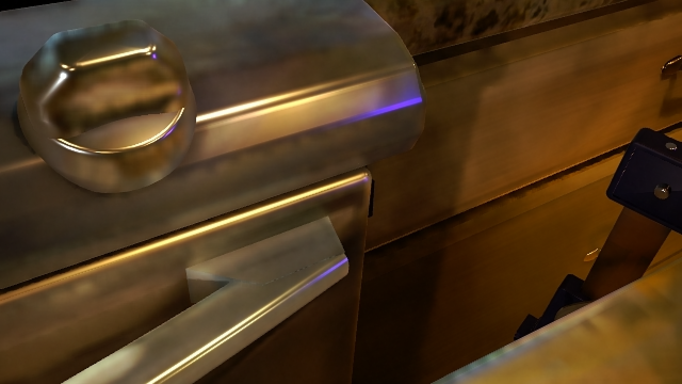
<question>Edge to edge, how wide is the stove knob?</question>
<answer>1.9 in</answer>
